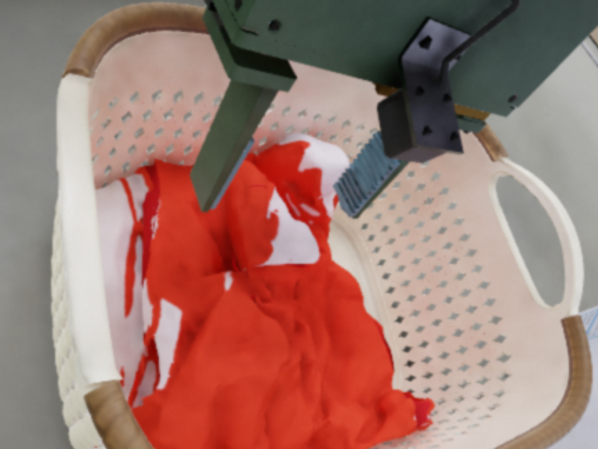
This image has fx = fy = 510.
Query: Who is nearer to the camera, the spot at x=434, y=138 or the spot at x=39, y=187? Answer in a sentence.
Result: The spot at x=434, y=138 is closer.
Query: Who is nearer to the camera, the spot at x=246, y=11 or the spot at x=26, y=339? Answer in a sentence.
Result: The spot at x=246, y=11 is closer.
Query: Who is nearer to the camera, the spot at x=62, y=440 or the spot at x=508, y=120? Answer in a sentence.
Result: The spot at x=62, y=440 is closer.
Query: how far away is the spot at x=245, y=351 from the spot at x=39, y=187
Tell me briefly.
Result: Looks like 181 mm.
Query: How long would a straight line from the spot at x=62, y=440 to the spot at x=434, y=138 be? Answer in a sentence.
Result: The distance is about 240 mm.
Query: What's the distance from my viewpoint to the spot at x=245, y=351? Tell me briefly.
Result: About 241 mm from the camera.
